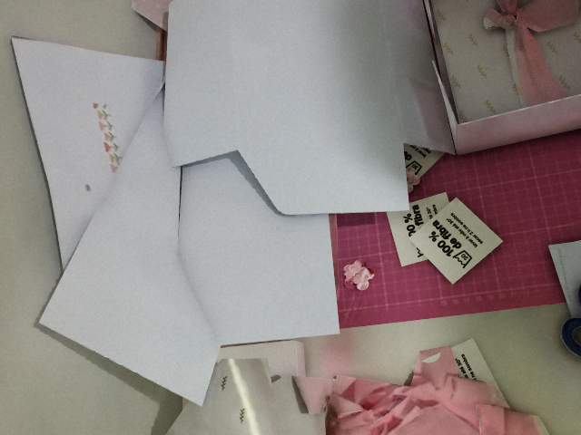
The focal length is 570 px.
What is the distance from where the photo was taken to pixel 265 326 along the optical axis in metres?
0.447

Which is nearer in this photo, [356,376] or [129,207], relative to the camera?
[129,207]

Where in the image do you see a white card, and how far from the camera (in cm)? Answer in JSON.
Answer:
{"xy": [454, 247], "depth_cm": 52.9}

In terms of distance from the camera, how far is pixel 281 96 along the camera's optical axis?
0.540 metres

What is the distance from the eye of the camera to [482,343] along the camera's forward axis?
1.641 feet

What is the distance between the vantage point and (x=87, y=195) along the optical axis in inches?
18.03

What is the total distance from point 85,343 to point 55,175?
0.133 metres

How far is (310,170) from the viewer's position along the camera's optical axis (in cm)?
51.1

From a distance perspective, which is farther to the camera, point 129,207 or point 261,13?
point 261,13

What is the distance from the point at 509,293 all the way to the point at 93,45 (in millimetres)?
440

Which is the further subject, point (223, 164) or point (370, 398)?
point (223, 164)

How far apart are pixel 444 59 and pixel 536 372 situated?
324 mm

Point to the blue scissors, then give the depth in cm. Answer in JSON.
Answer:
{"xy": [569, 327], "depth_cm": 46.5}

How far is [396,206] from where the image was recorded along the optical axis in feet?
1.642

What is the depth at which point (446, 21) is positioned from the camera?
0.586 meters

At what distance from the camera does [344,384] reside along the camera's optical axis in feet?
1.684

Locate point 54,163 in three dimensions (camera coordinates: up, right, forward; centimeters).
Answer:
(4.1, -18.0, 43.5)

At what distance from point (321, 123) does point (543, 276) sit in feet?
0.786

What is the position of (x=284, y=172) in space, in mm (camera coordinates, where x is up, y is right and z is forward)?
(40, -5, 509)

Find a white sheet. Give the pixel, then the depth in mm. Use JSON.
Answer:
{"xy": [113, 99], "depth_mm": 524}
